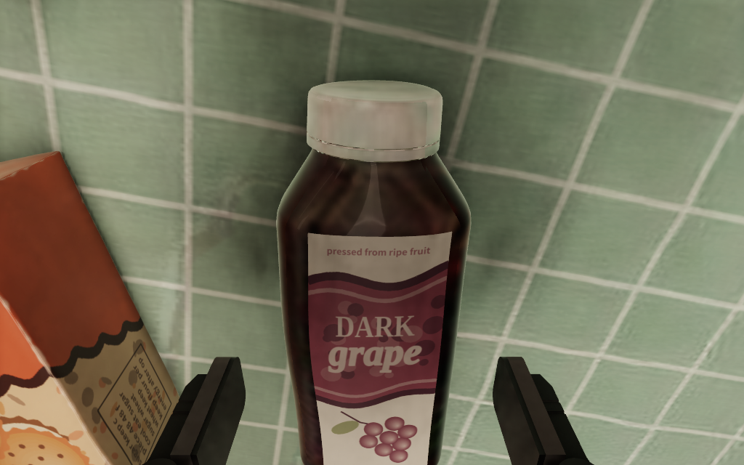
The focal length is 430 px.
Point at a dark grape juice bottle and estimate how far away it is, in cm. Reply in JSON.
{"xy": [386, 258], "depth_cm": 13.0}
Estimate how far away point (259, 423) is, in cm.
22.1
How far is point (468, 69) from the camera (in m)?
0.144
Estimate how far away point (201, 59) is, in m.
0.143
